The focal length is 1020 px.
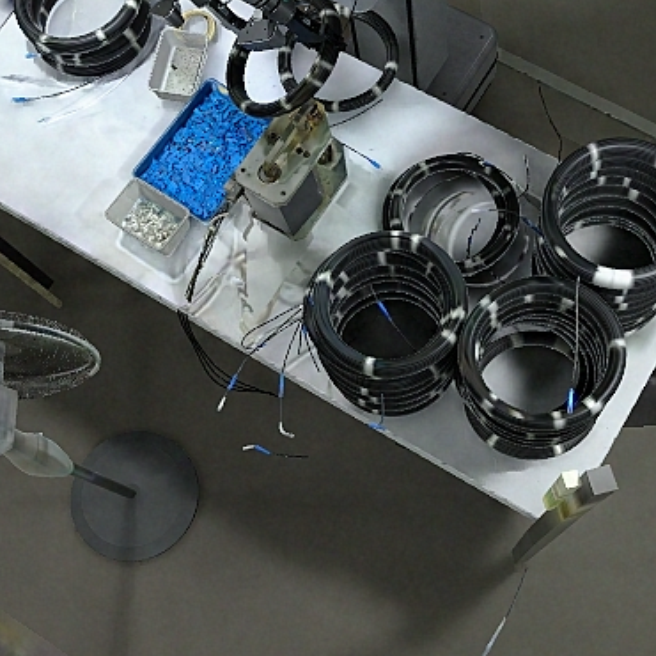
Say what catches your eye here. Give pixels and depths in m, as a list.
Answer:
- grey machine [286, 183]: 2.217 m

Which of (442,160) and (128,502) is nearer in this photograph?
(442,160)

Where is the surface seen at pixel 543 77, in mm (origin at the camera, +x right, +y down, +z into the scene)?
(688, -803, 3246)

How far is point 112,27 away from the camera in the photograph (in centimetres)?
247.2

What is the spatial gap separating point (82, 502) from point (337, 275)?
1357 mm

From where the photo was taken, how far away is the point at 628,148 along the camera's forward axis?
6.373 ft

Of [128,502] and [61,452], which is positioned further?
[128,502]

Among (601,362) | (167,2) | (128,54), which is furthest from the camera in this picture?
(128,54)

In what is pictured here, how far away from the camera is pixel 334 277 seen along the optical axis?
204.2 cm

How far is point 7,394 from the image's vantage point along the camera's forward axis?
2078 mm

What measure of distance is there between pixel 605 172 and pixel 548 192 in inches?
7.37

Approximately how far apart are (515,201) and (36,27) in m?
1.217

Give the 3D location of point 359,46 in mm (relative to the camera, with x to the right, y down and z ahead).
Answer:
(88, -791, 2889)

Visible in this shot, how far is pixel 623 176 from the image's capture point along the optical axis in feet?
6.731

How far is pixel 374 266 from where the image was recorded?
2.170 meters

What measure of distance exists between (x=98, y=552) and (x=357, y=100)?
1.493 meters

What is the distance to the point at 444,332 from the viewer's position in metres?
1.956

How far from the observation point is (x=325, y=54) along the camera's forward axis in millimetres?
2087
